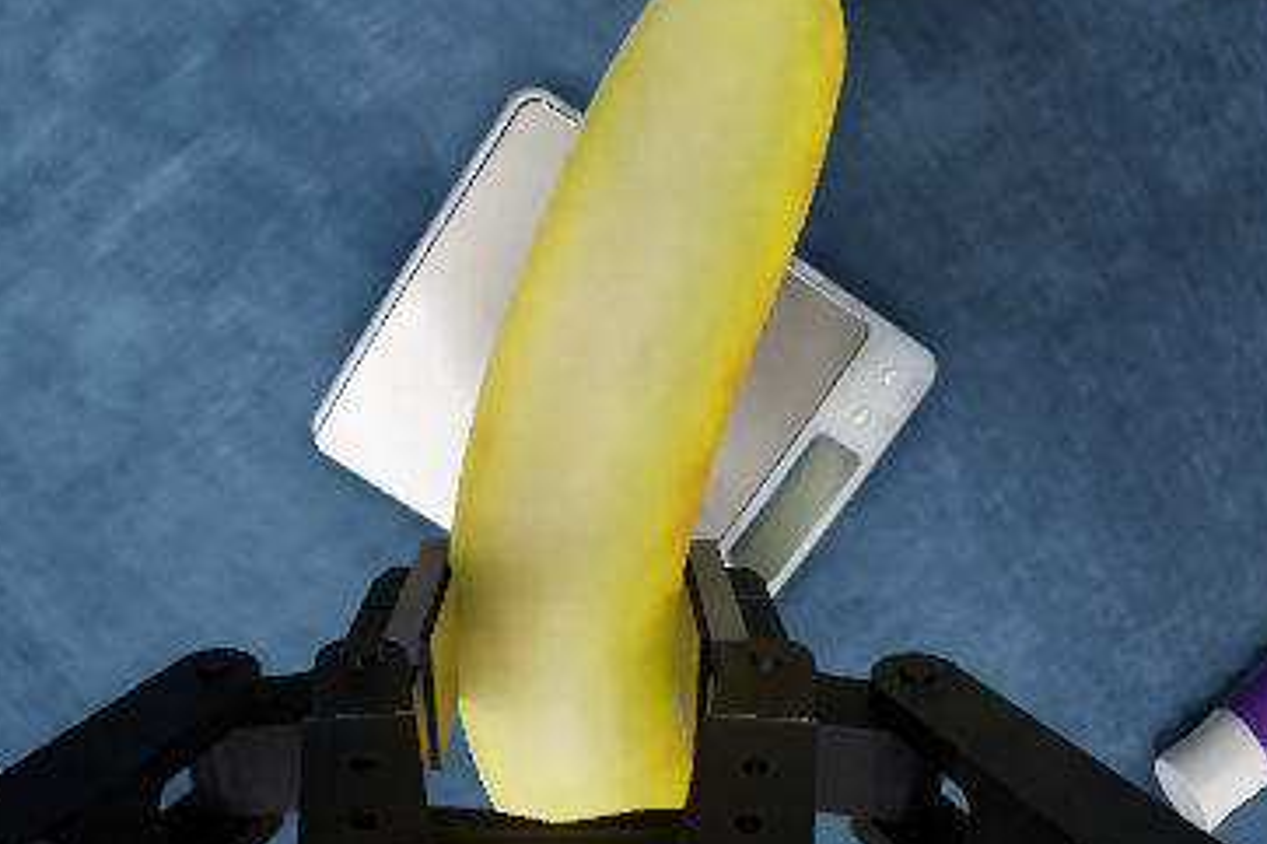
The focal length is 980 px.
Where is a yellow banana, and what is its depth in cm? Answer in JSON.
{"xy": [579, 695], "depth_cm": 13.7}
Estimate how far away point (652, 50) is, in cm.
12.8
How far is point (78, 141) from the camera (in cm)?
23.4
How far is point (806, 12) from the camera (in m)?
0.13
